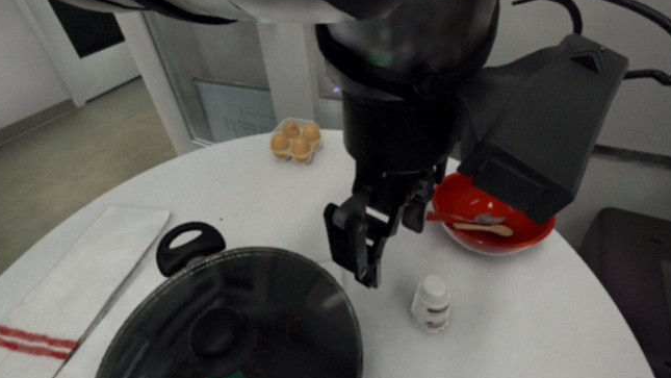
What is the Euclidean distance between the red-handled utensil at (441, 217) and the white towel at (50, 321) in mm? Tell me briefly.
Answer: About 560 millimetres, straight-line.
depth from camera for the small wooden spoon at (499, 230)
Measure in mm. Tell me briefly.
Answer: The small wooden spoon at (499, 230) sits about 517 millimetres away.
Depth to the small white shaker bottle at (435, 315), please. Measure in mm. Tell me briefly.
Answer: It's 405 millimetres away.
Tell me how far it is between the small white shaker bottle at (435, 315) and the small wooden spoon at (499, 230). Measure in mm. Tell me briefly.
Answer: My estimate is 189 millimetres.
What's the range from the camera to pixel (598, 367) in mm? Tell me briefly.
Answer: I'd say 390 millimetres.
